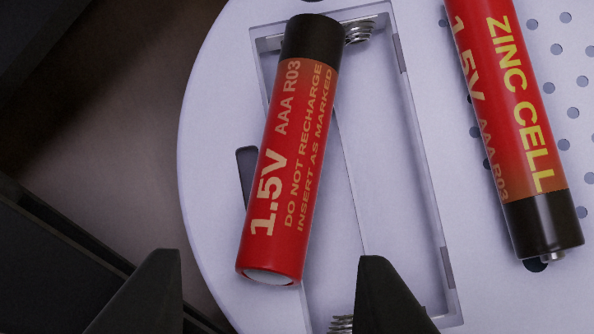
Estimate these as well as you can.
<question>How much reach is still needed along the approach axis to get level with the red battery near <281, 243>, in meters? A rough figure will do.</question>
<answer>0.02 meters</answer>
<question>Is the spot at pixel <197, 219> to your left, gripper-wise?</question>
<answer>yes</answer>
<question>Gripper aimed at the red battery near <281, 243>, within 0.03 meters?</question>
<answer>yes</answer>
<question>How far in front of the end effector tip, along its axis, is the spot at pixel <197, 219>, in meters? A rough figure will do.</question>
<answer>0.03 meters</answer>
